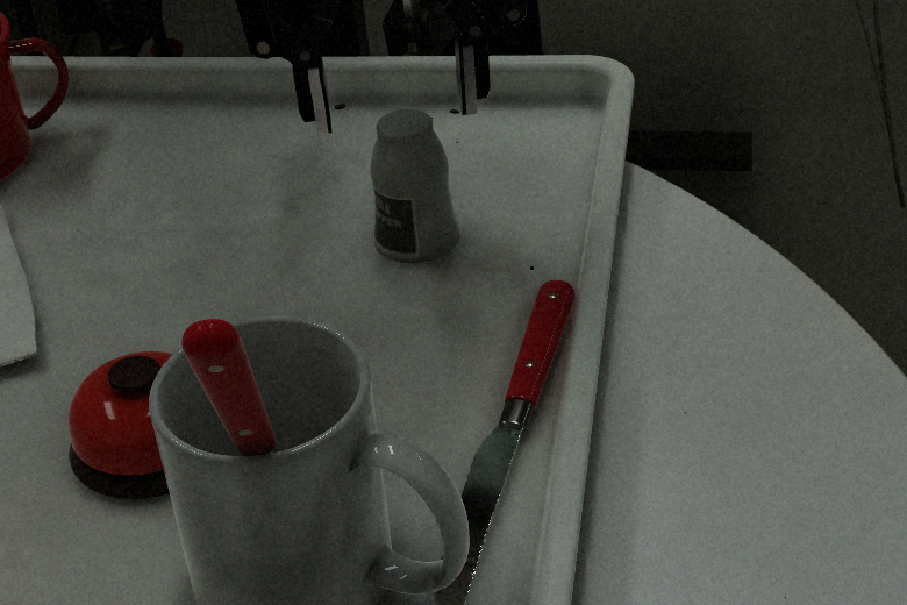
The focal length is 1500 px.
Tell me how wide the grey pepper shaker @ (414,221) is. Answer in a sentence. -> From the image, the width of the grey pepper shaker @ (414,221) is estimated at 0.037 meters.
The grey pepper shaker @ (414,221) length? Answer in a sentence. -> The true length of the grey pepper shaker @ (414,221), not its pixel size, is 0.078 meters.
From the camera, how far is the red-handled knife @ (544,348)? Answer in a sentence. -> The camera's distance to the red-handled knife @ (544,348) comes out to 0.676 meters.
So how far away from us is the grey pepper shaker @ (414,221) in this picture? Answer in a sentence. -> The scene depth at the grey pepper shaker @ (414,221) is 0.746 meters.
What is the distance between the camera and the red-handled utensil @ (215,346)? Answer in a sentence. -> Relative to the camera, the red-handled utensil @ (215,346) sits at a depth of 0.447 meters.
